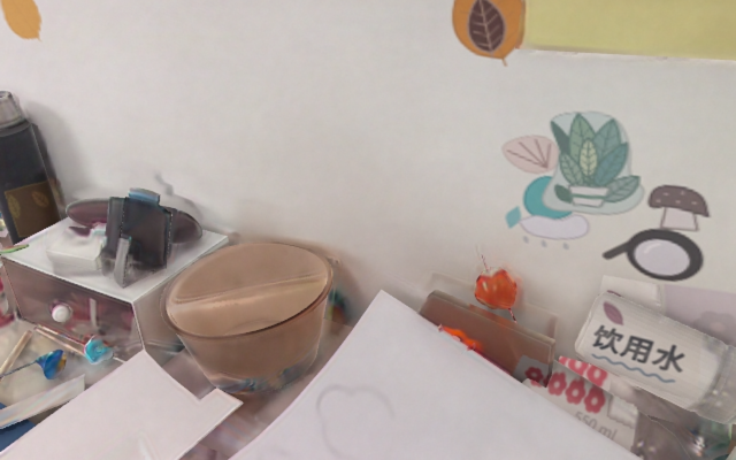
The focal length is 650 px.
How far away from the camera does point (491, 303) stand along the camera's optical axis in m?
0.577

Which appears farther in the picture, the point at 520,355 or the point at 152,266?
the point at 152,266

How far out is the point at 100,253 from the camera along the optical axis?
0.687 metres

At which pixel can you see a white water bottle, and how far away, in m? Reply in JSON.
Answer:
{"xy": [669, 361], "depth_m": 0.494}

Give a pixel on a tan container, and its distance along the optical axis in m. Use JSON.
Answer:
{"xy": [245, 340], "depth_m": 0.581}

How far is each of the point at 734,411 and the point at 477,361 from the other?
0.641 feet

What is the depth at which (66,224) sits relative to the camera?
30.61 inches

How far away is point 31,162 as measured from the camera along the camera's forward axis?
827mm

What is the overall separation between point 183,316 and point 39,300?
0.624ft

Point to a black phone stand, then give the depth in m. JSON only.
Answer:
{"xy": [125, 230], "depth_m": 0.661}

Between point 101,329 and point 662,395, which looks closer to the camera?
point 662,395

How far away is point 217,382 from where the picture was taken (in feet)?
2.093

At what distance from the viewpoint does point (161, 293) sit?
0.662m

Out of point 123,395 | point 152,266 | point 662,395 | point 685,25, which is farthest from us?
point 152,266

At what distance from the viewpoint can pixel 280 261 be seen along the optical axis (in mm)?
722

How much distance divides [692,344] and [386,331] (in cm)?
24.8

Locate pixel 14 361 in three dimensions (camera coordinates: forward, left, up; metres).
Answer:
(0.694, 0.380, -0.142)

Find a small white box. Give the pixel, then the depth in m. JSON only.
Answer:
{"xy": [75, 243], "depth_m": 0.707}

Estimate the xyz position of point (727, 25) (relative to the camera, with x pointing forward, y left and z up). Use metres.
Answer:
(0.421, -0.235, 0.133)

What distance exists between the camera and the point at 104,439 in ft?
1.758

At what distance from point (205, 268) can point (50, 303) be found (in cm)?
18.1
